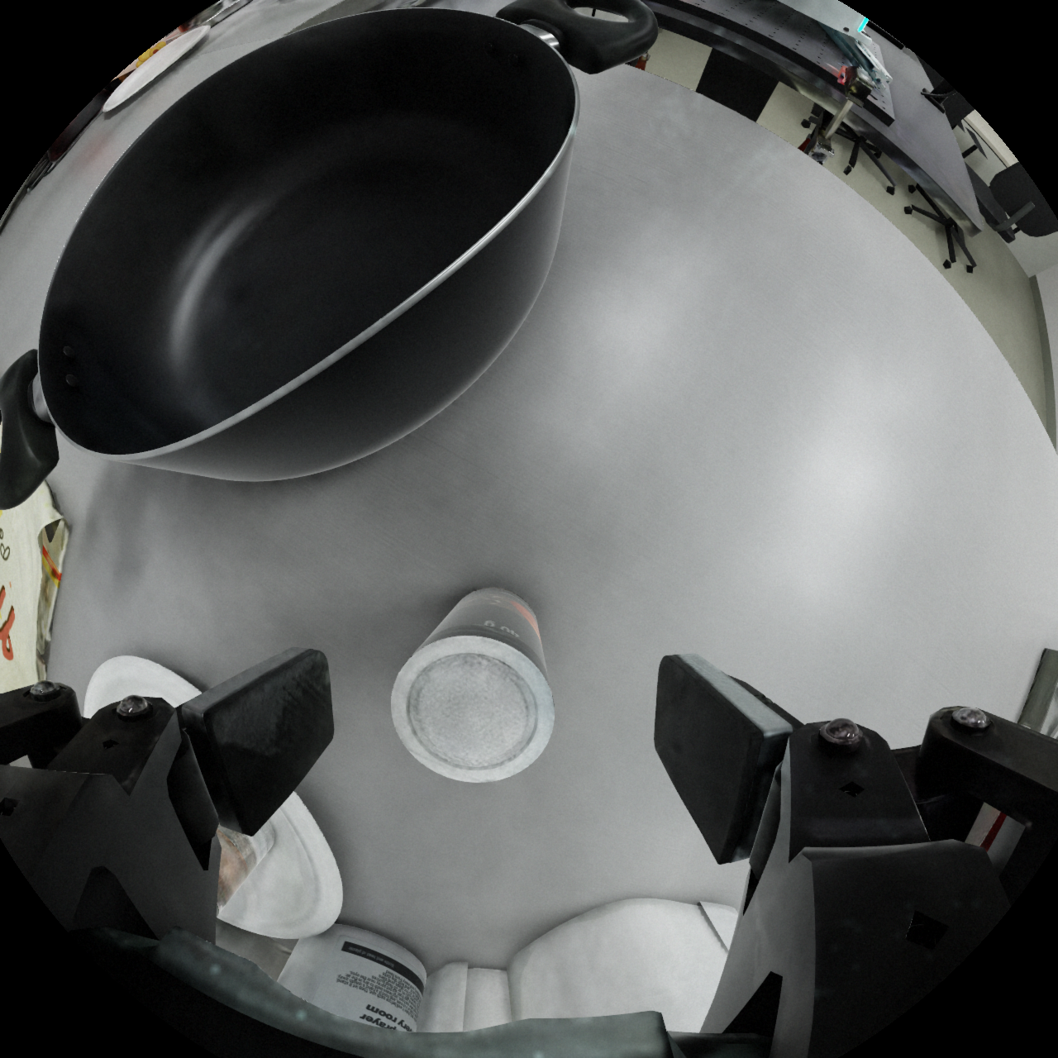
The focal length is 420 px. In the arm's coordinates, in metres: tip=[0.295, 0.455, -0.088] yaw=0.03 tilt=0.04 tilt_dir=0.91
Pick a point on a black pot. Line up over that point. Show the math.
Black pot: pixel (315, 224)
Going straight down, the gripper lands at: (493, 676)
Error right in the picture ≈ -0.116 m
Error up in the picture ≈ 0.219 m
Picture right, in the arm's axes = (cos(yaw), sin(yaw)) = (cos(0.03), sin(0.03)) = (1.000, 0.030)
Picture up, in the arm's axes = (-sin(yaw), cos(yaw)) = (-0.030, 1.000)
Move = error right × picture right + error up × picture up = -0.116 × (1.000, 0.030) + 0.219 × (-0.030, 1.000) = (-0.123, 0.216) m
New position = tip + move = (0.295, 0.455) + (-0.123, 0.216) = (0.172, 0.671) m
Length of the move = √((-0.123)² + 0.216²) = 0.249 m
Lined up already (within 0.02 m)? 0.249 ≥ 0.02, so no
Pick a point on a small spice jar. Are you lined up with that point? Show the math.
Small spice jar: pixel (522, 623)
Going straight down, the gripper lands at: (493, 676)
Error right in the picture ≈ 0.007 m
Error up in the picture ≈ 0.006 m
Picture right, in the arm's axes = (cos(yaw), sin(yaw)) = (cos(0.03), sin(0.03)) = (1.000, 0.030)
Picture up, in the arm's axes = (-sin(yaw), cos(yaw)) = (-0.030, 1.000)
Move = error right × picture right + error up × picture up = 0.007 × (1.000, 0.030) + 0.006 × (-0.030, 1.000) = (0.007, 0.006) m
New position = tip + move = (0.295, 0.455) + (0.007, 0.006) = (0.302, 0.461) m
Length of the move = √(0.007² + 0.006²) = 0.009 m
Lined up (within 0.02 m)? 0.009 < 0.02, so yes
